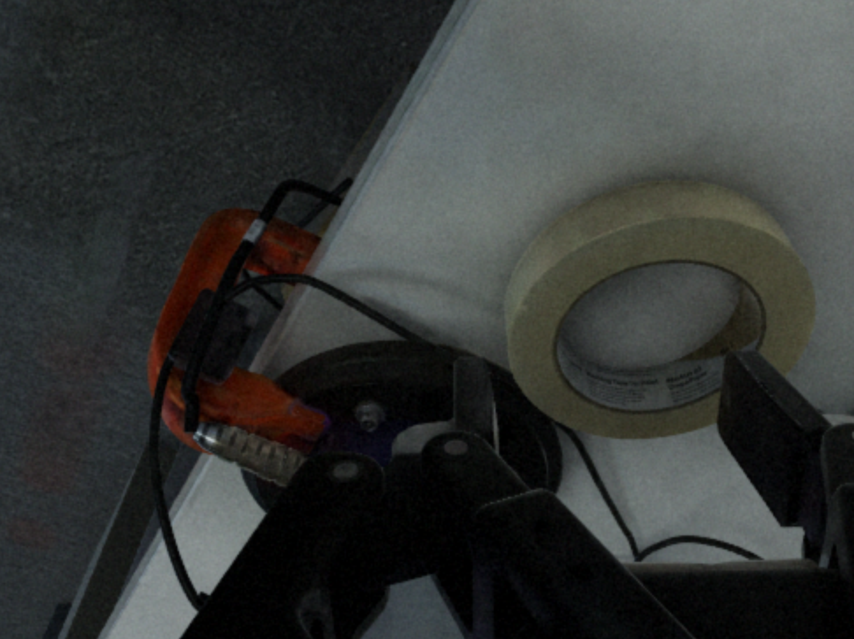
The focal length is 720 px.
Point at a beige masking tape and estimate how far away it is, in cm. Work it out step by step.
Location: (777, 327)
Opposite edges: (524, 394), (780, 224)
Size in pixels = √((780 − 524)² + (394 − 224)²) = 307 px
True size ≈ 11.6 cm
Distance from the camera = focal length × true size / size in pixels = 720 × 11.6 / 307 = 27.2 cm
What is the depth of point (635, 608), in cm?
8.1
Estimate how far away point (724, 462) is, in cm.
36.9
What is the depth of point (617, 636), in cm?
7.8
